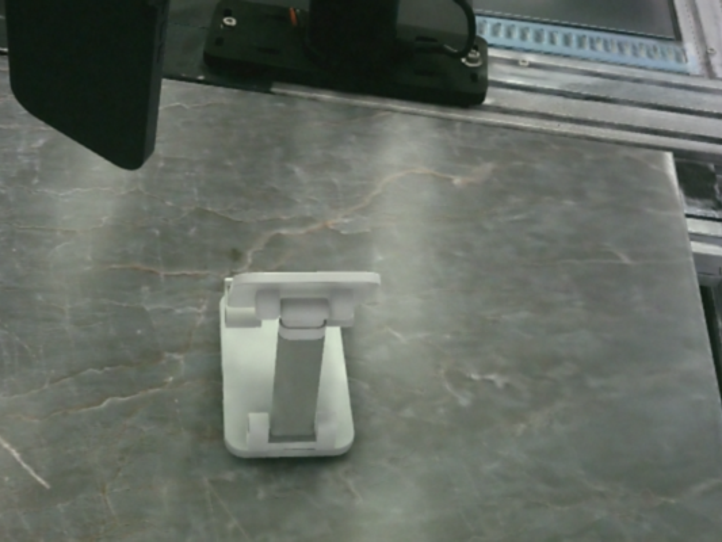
<question>Please give distance of the white phone stand near (x=300, y=393) from the point at (x=435, y=469). Report lengths in centimeters.</question>
<answer>8.9 centimetres</answer>
<question>Guess how far the white phone stand near (x=300, y=393) is from the lens. Report lengths in centimeters.</question>
<answer>54.4 centimetres</answer>
<question>What's the distance to the point at (x=581, y=539) from the camera position in centimeters?</question>
<answer>56.5 centimetres</answer>
<question>Find the real distance, not the image one, between the point at (x=83, y=313) and the point at (x=155, y=523). Report lengths in centimeters.</question>
<answer>14.0 centimetres</answer>
